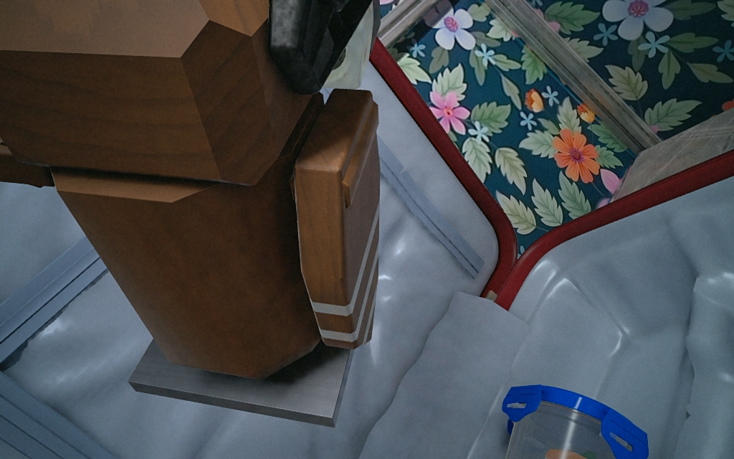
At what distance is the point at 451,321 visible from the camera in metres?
0.425

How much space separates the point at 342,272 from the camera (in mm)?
92

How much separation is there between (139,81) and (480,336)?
0.381 m

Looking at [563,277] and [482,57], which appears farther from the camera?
[482,57]

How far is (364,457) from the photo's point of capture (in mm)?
362

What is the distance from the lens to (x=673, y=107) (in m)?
0.712

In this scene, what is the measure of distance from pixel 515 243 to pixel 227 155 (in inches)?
17.13

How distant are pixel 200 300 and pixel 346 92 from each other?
0.052 meters

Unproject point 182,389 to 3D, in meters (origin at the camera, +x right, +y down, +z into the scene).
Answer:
(-0.051, 0.044, 0.132)

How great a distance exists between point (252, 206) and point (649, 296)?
1.319 ft

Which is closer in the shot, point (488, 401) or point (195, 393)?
point (195, 393)

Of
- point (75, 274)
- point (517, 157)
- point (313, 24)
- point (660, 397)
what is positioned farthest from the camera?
point (517, 157)

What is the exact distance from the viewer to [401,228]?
0.441 metres

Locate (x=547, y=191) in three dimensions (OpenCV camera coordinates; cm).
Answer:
(25.5, -5.4, 67.8)

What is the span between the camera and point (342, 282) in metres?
0.094

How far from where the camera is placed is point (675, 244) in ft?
1.161

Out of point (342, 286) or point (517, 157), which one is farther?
point (517, 157)

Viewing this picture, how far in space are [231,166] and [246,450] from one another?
0.306 metres

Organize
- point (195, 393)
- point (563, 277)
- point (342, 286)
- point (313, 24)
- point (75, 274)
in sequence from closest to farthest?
1. point (313, 24)
2. point (342, 286)
3. point (195, 393)
4. point (75, 274)
5. point (563, 277)

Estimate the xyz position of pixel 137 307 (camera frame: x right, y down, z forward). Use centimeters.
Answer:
(-4.9, 1.7, 10.3)

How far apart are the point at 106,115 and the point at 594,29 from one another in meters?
0.783

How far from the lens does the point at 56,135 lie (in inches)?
2.99

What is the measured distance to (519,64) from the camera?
73.5 centimetres
